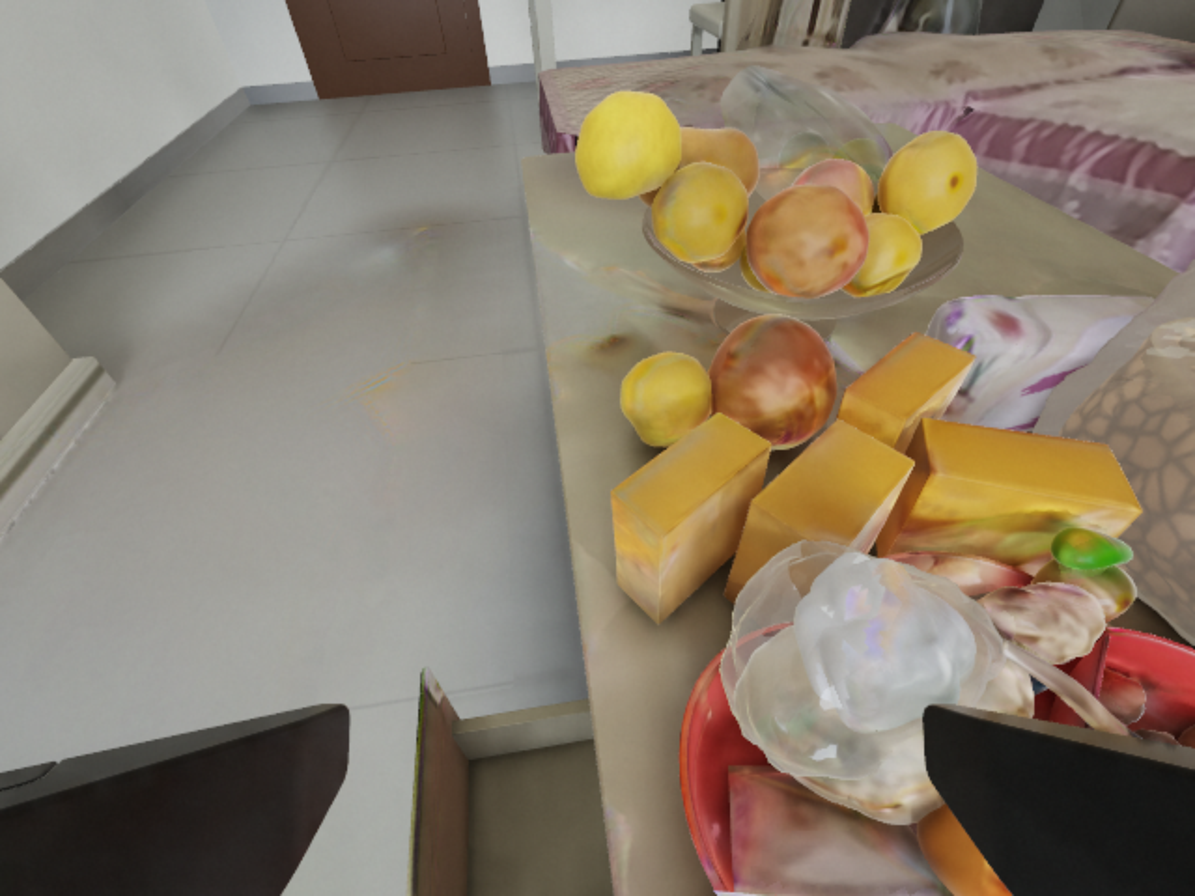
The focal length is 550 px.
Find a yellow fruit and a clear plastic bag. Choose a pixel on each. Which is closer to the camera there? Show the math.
Yellow fruit: at (656, 392), depth ≈ 38.4 cm
Clear plastic bag: at (869, 654), depth ≈ 19.5 cm
Depths: 19.5 < 38.4
Closer: clear plastic bag
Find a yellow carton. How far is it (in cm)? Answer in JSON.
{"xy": [689, 488], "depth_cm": 29.4}
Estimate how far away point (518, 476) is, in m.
1.04
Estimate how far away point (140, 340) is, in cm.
144.3
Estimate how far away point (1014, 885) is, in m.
0.06
